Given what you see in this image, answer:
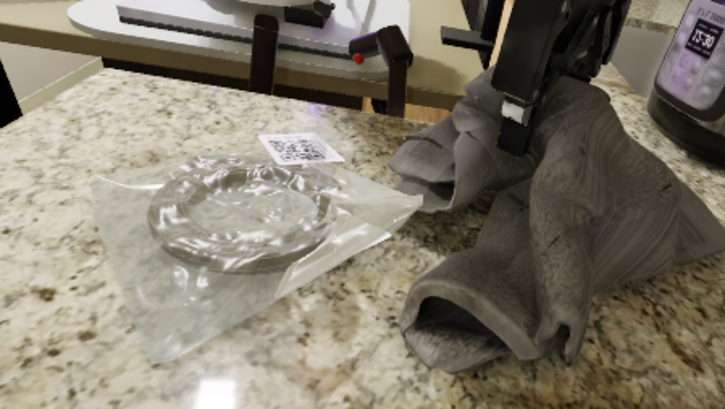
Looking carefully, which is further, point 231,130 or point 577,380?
point 231,130

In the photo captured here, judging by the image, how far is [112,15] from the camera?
0.67 meters

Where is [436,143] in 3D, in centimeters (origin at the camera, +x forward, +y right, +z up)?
(36.5, 6.1, 4.5)

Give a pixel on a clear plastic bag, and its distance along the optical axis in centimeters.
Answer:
[225,243], 30.3 centimeters

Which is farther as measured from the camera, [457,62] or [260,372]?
[457,62]

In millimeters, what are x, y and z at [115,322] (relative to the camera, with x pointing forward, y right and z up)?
(273, -127, -65)

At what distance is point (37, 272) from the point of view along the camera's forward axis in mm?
302

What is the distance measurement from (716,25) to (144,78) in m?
0.59

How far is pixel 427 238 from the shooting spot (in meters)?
0.35

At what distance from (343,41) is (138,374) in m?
0.50

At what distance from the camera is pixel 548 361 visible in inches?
10.20

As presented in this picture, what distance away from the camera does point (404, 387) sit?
0.24m

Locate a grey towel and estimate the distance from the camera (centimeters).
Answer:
(612,194), 28.5 centimeters

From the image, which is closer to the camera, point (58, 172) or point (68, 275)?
point (68, 275)

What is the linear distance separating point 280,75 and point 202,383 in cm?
45.6

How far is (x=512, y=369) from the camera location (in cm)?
25.4

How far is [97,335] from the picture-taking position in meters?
0.27

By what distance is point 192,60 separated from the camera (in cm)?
63.1

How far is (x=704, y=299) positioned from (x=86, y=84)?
1.891 ft
